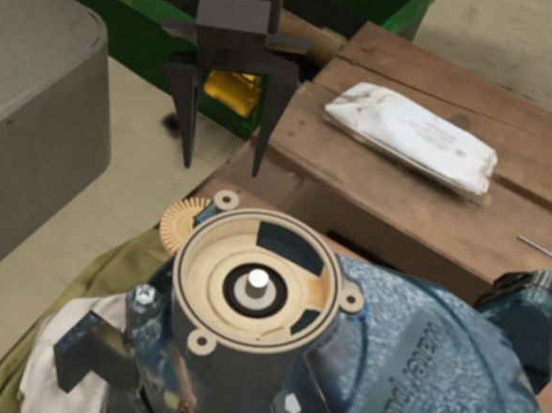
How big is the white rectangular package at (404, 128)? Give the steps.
Physical span ≈ 14.9 cm
Endpoints: (343, 93), (491, 177)
Span in pixels = √((491 − 343)² + (177 − 93)²) = 170 px
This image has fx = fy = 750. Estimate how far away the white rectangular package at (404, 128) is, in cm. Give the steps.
Depth = focal length × physical span ÷ span in pixels = 750 × 14.9 ÷ 170 = 65.7 cm
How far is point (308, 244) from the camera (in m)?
0.363
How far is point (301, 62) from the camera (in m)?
1.064
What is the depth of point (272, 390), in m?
0.349
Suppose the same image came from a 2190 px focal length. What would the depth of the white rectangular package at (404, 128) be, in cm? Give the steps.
Depth = focal length × physical span ÷ span in pixels = 2190 × 14.9 ÷ 170 = 191.9 cm
